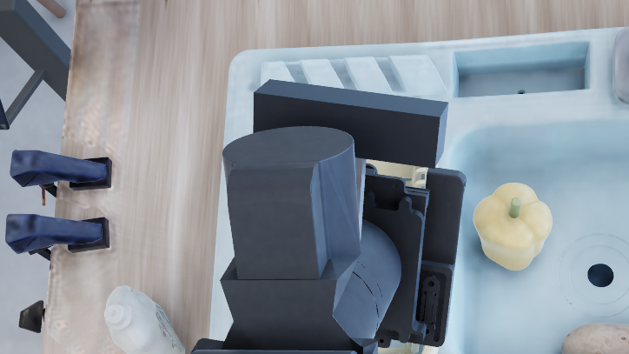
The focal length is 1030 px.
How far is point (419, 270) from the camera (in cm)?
55.3
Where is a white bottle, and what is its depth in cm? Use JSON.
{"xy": [155, 342], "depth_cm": 73.8}
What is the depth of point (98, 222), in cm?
82.0
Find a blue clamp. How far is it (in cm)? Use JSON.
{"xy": [93, 177], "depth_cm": 81.9}
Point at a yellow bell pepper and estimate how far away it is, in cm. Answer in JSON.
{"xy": [509, 215], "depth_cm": 68.8}
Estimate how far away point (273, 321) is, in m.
0.436
